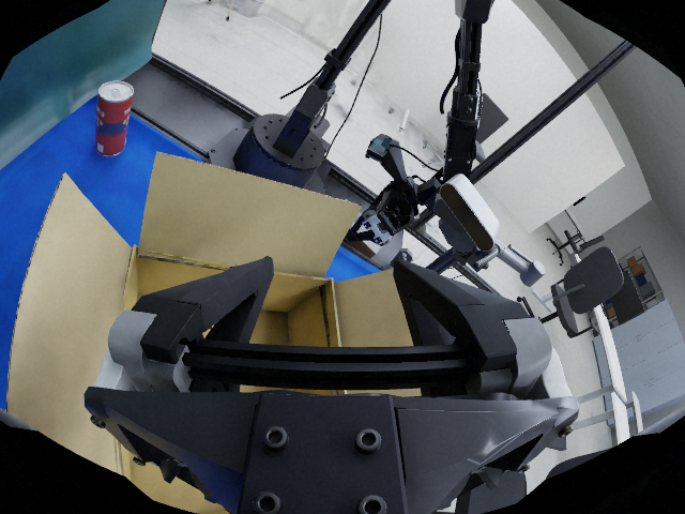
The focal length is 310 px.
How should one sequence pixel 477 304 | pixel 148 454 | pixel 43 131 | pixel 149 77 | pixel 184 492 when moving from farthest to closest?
pixel 149 77, pixel 43 131, pixel 184 492, pixel 477 304, pixel 148 454

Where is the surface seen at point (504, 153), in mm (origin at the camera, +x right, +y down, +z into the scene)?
(314, -200, 518)

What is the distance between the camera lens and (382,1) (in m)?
0.261

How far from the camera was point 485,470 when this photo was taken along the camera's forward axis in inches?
2.86

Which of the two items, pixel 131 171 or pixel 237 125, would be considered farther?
pixel 237 125

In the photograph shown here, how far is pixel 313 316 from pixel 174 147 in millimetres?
342

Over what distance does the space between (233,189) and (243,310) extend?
0.142 metres

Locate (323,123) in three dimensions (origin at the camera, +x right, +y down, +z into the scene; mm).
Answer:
(-38, -270, 585)

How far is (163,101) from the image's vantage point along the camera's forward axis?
18.53 inches

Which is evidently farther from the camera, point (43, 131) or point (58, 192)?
point (43, 131)

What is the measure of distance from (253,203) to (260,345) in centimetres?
19.1

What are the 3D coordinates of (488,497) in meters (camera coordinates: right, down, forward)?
(0.503, 0.827, 0.748)

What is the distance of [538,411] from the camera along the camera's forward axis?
0.062 m

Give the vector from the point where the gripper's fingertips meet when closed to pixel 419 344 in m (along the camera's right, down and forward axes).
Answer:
(0.038, 0.036, -0.037)

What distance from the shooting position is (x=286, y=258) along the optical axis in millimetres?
310

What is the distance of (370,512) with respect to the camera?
1.35 inches

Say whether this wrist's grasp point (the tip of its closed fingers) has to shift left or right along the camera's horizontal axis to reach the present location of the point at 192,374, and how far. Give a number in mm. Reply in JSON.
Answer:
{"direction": "left", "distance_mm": 43}

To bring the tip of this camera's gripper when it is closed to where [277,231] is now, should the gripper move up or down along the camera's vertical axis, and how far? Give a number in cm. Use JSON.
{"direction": "up", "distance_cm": 2.5}

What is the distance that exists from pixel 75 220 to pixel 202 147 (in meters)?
0.369

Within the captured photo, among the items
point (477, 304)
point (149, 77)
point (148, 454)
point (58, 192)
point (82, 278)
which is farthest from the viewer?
point (149, 77)

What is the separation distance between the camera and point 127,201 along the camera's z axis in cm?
34.9

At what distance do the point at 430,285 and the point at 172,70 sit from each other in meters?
0.690

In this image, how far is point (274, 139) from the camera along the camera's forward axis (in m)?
0.424

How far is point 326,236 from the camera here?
1.039 feet

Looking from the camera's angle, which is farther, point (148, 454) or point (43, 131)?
point (43, 131)

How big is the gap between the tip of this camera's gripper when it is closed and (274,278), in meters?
0.171

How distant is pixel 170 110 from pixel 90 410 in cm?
57.6
